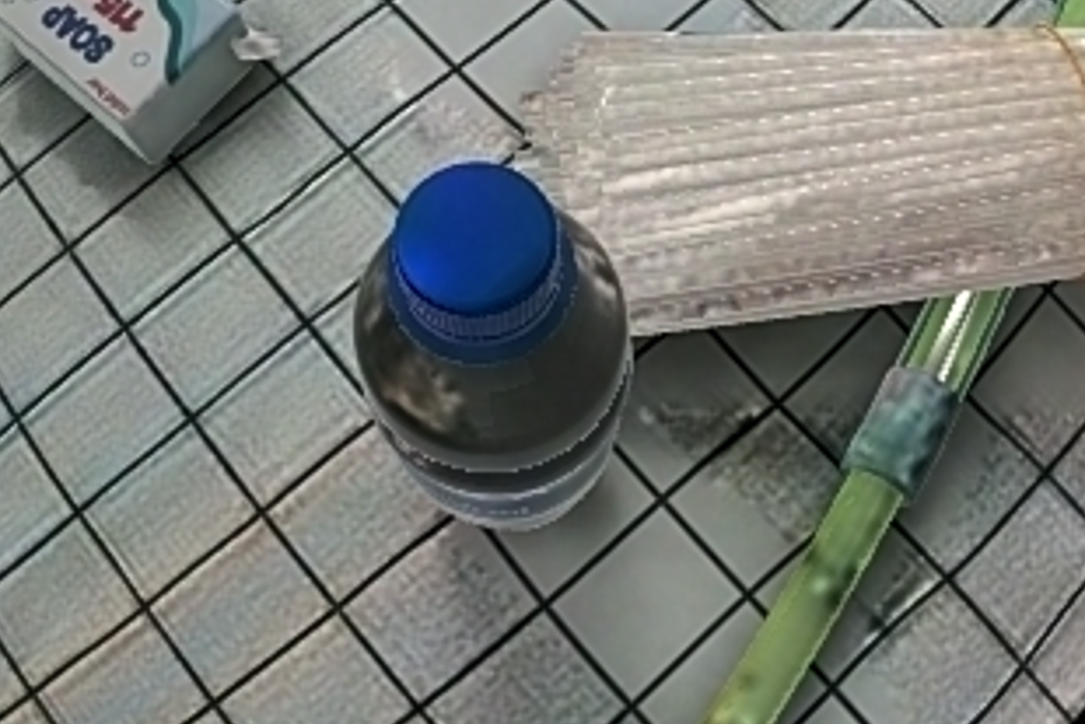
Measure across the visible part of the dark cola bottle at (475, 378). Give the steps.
Physical span ≈ 5.0 cm
Opposite edges: (367, 399), (633, 348)
Span in the image = sqrt((633 - 367)^2 + (399 - 348)^2) = 271 px
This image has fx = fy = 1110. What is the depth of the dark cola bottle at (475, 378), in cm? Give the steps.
Depth = focal length * physical span / span in the image = 1110 * 5.0 / 271 = 20.5 cm
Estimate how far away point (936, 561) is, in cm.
29.2
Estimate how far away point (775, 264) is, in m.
0.28
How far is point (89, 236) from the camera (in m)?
0.36
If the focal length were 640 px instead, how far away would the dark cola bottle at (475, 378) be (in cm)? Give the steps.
Depth = focal length * physical span / span in the image = 640 * 5.0 / 271 = 11.8 cm
